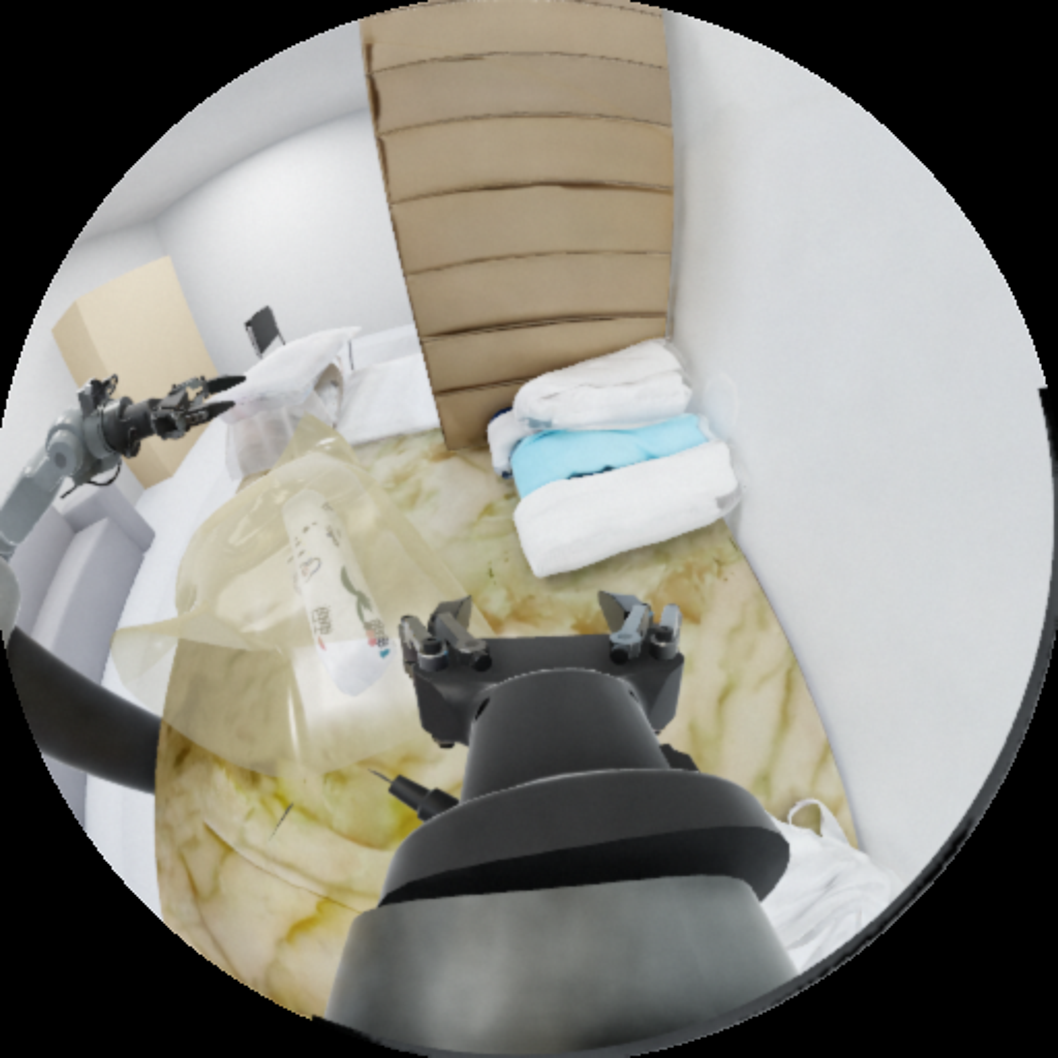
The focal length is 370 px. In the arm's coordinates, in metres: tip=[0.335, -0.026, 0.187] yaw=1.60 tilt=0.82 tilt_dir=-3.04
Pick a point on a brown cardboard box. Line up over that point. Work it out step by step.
Brown cardboard box: at (472, 358)
Going straight down, the gripper lands at: (542, 656)
Error right in the image ~ -0.057 m
Error up in the image ~ 0.311 m
Image right, in the arm's axes = (cos(yaw), sin(yaw)) = (cos(1.60), sin(1.60)) = (-0.029, 1.000)
Image up, in the arm's axes = (-sin(yaw), cos(yaw)) = (-1.000, -0.029)
Move = error right * image right + error up * image up = -0.057 * (-0.029, 1.000) + 0.311 * (-1.000, -0.029) = (-0.309, -0.066) m
New position = tip + move = (0.335, -0.026) + (-0.309, -0.066) = (0.026, -0.092) m
Distance to move = sqrt((-0.309)**2 + (-0.066)**2) = 0.316 m
Lined up before moving (within 0.02 m)? 0.316 >= 0.02, so no
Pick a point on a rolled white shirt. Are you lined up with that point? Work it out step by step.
Rolled white shirt: at (592, 517)
Going straight down, the gripper lands at: (542, 656)
Error right in the image ~ 0.054 m
Error up in the image ~ 0.103 m
Image right, in the arm's axes = (cos(yaw), sin(yaw)) = (cos(1.60), sin(1.60)) = (-0.029, 1.000)
Image up, in the arm's axes = (-sin(yaw), cos(yaw)) = (-1.000, -0.029)
Move = error right * image right + error up * image up = 0.054 * (-0.029, 1.000) + 0.103 * (-1.000, -0.029) = (-0.105, 0.051) m
New position = tip + move = (0.335, -0.026) + (-0.105, 0.051) = (0.230, 0.025) m
Distance to move = sqrt((-0.105)**2 + 0.051**2) = 0.117 m
Lined up (within 0.02 m)? 0.117 >= 0.02, so no
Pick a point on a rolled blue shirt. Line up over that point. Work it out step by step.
Rolled blue shirt: at (620, 447)
Going straight down, the gripper lands at: (542, 656)
Error right in the image ~ 0.104 m
Error up in the image ~ 0.204 m
Image right, in the arm's axes = (cos(yaw), sin(yaw)) = (cos(1.60), sin(1.60)) = (-0.029, 1.000)
Image up, in the arm's axes = (-sin(yaw), cos(yaw)) = (-1.000, -0.029)
Move = error right * image right + error up * image up = 0.104 * (-0.029, 1.000) + 0.204 * (-1.000, -0.029) = (-0.207, 0.098) m
New position = tip + move = (0.335, -0.026) + (-0.207, 0.098) = (0.128, 0.072) m
Distance to move = sqrt((-0.207)**2 + 0.098**2) = 0.229 m
Lined up before moving (within 0.02 m)? 0.229 >= 0.02, so no
